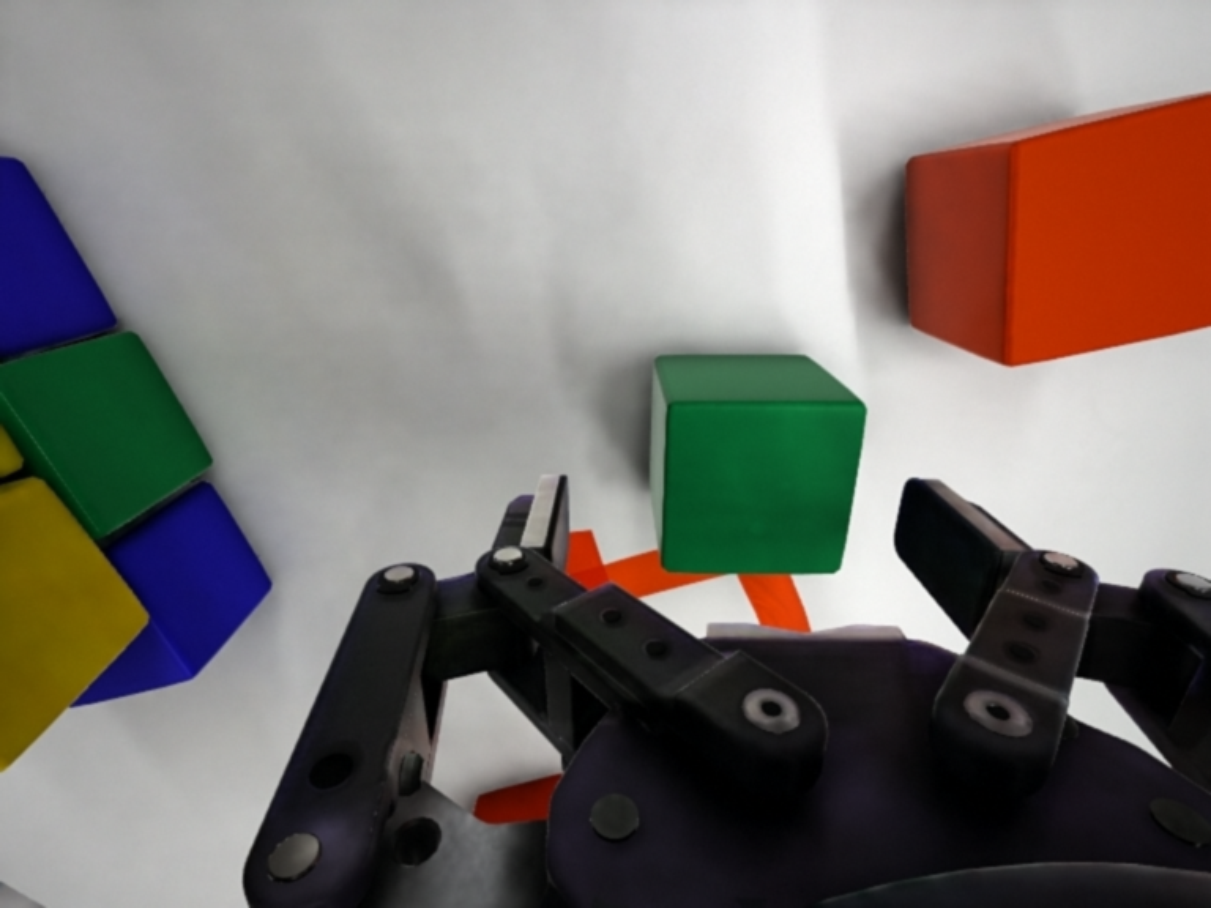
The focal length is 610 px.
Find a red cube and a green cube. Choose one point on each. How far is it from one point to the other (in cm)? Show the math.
Red cube: pixel (983, 223), depth ≈ 13.9 cm
Green cube: pixel (716, 443), depth ≈ 15.1 cm
Offset across the image ≈ 7.7 cm
Depth offset = 15.1 - 13.9 = 1.2 cm
Total distance = √(offset across the image² + depth offset²) = √(7.7² + 1.2²) = 7.8 cm
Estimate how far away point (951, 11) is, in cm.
15.7
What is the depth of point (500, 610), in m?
0.108
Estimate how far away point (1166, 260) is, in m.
0.132
